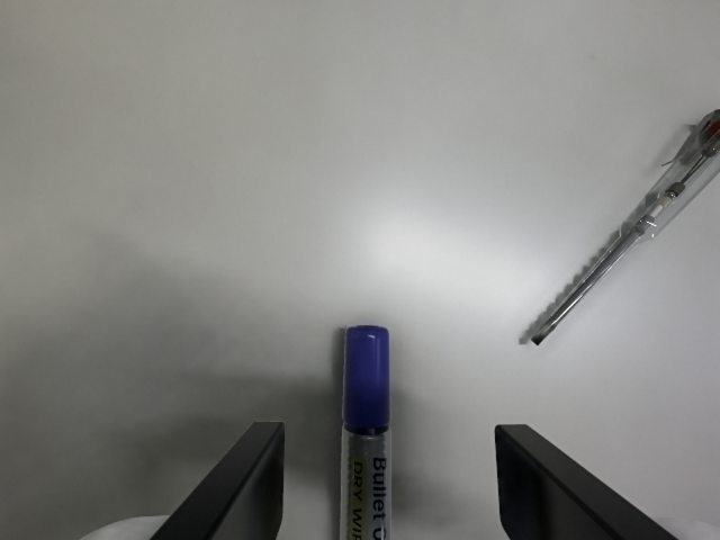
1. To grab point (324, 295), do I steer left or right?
Left
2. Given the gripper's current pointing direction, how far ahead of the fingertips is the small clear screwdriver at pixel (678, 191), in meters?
Approx. 0.043 m
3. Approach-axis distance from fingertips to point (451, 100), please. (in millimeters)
Approx. 58 mm
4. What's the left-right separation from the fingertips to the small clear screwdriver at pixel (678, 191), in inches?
4.9 in to the right
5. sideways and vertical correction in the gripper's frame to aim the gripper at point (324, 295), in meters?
0.022 m to the left / 0.042 m up
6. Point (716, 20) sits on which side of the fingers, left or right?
Right
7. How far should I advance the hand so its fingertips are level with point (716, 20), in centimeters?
Approx. 5.8 cm
